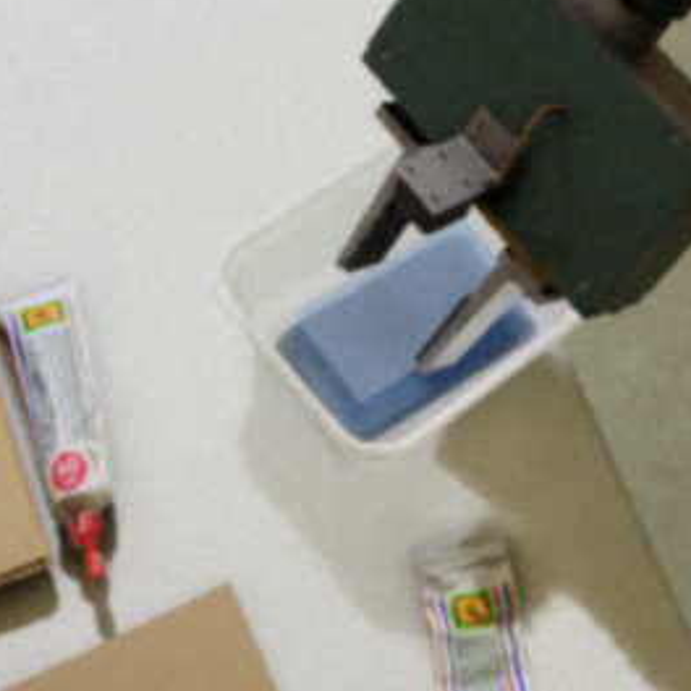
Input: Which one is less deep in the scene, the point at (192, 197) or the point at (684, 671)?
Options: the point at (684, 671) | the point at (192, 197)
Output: the point at (684, 671)
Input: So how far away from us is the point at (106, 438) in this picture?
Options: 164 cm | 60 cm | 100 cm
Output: 60 cm
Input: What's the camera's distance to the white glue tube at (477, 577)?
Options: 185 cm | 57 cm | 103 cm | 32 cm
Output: 57 cm
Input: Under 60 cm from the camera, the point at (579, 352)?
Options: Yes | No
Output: No
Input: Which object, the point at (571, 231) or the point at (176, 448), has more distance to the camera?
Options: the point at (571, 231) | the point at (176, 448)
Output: the point at (176, 448)
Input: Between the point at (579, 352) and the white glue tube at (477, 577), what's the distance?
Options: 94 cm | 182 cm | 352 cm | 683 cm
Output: 94 cm
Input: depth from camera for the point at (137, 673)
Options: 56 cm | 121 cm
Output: 56 cm
